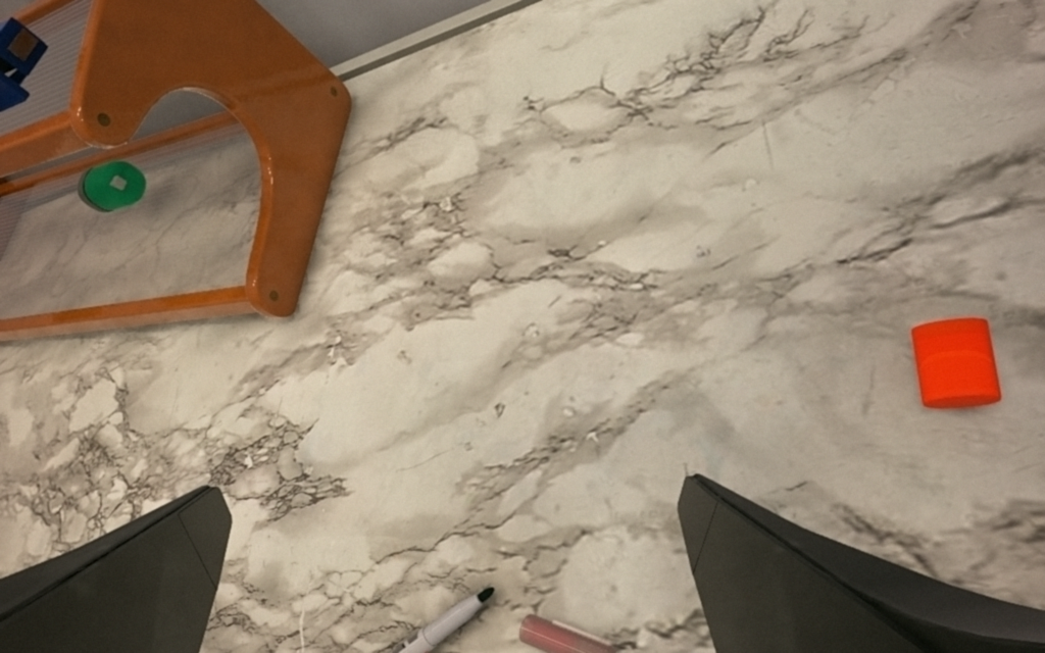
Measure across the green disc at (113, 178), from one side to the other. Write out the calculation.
Real size ≈ 3.7 cm
Edges: (108, 163), (123, 207)
Apparent size = sqrt((123 - 108)^2 + (207 - 163)^2) = 46 px
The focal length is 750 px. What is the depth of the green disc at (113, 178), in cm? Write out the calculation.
Depth = focal length * real size / apparent size = 750 * 3.7 / 46 = 60.3 cm
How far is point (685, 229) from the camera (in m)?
0.38
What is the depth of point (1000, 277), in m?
0.29
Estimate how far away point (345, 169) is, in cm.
54.1
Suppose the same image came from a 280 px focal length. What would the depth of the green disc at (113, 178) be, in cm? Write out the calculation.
Depth = focal length * real size / apparent size = 280 * 3.7 / 46 = 22.5 cm
